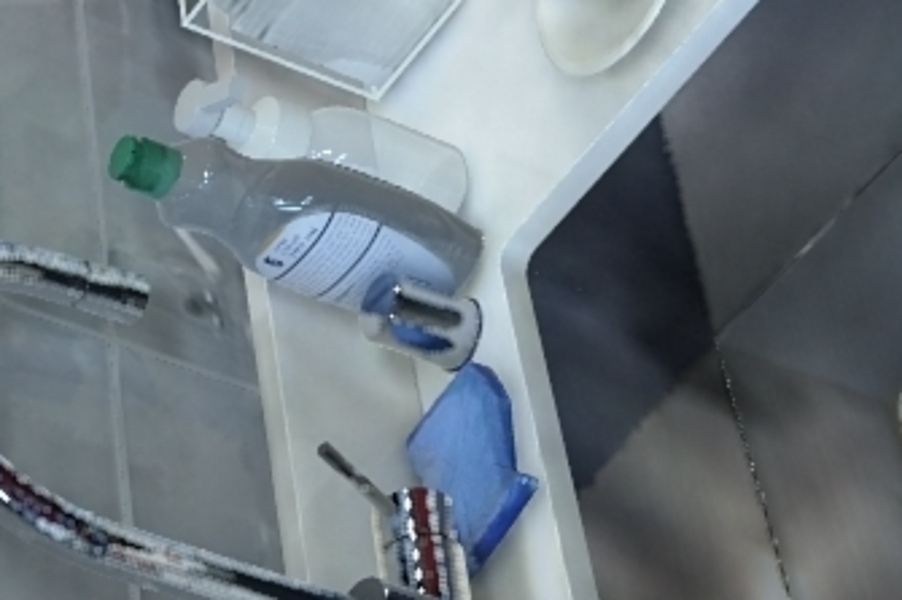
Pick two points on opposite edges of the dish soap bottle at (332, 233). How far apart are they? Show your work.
Physical size ≈ 22.8 cm
Edge pixels: (113, 151), (465, 283)
Apparent size = √((465 − 113)² + (283 − 151)²) = 376 px
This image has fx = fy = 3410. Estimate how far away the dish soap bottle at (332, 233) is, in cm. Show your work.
Distance from the camera = focal length × physical size / apparent size = 3410 × 22.8 / 376 = 206.8 cm
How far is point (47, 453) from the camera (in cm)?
181.5
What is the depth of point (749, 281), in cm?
204.3
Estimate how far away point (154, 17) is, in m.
2.164
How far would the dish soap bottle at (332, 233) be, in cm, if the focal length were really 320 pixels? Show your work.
Distance from the camera = focal length × physical size / apparent size = 320 × 22.8 / 376 = 19.4 cm
